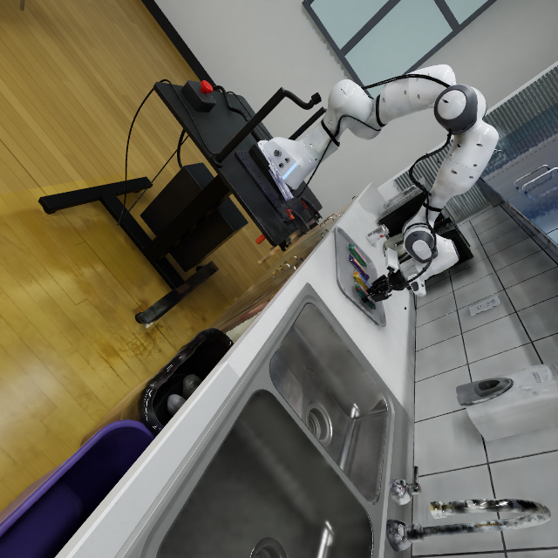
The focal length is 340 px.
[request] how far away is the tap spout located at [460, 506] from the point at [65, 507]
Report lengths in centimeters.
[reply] About 111.1 centimeters.
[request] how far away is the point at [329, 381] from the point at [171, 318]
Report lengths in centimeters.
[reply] About 91.1 centimeters.
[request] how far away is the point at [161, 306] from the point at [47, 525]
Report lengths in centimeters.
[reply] About 82.9 centimeters.
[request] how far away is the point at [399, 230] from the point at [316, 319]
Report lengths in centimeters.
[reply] About 124.7 centimeters.
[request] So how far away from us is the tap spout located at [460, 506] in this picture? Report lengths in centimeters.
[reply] About 52.6 centimeters.
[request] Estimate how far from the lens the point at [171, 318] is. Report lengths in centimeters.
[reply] About 167.0 centimeters.
